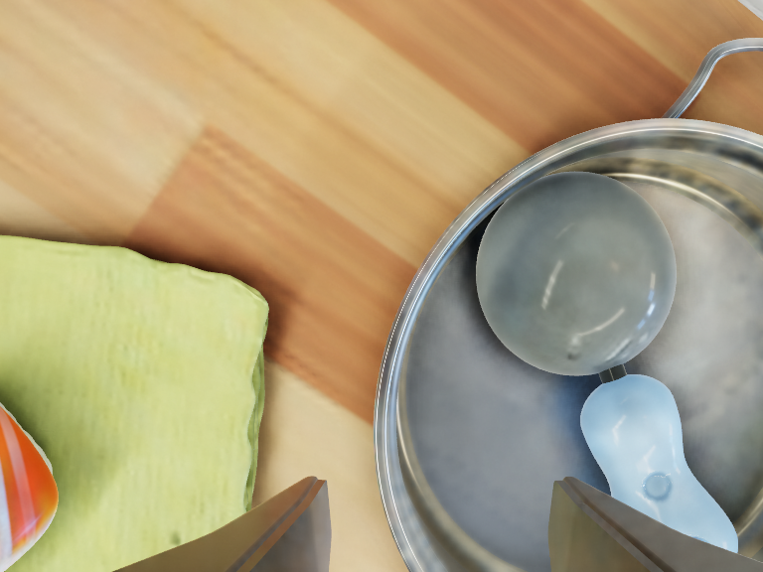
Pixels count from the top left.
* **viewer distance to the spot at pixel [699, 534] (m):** 0.185
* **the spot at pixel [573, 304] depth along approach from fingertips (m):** 0.048
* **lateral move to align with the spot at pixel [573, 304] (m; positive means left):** -0.023
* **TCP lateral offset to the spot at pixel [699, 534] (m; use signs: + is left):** -0.047
